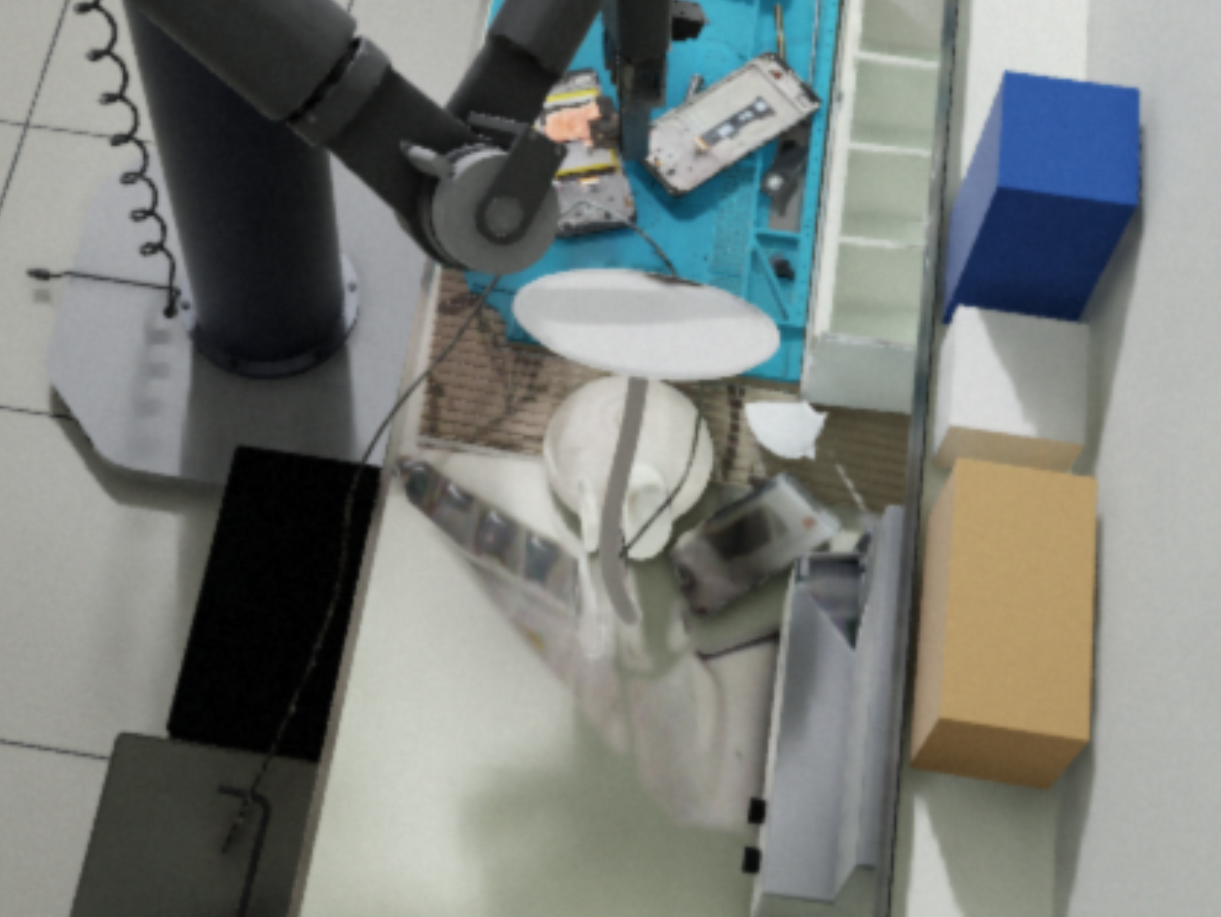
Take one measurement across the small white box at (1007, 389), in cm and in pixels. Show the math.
Real size ≈ 9.4 cm
Opposite edges: (938, 386), (1086, 393)
Size in the image = sqrt((1086 - 938)^2 + (393 - 386)^2) = 148 px
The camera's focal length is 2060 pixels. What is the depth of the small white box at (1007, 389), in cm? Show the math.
Depth = focal length * real size / size in the image = 2060 * 9.4 / 148 = 130.8 cm
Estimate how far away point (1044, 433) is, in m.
1.311
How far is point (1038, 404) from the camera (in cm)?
132.1
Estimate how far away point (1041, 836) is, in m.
1.253
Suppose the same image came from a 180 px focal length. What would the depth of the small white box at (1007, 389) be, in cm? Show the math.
Depth = focal length * real size / size in the image = 180 * 9.4 / 148 = 11.4 cm
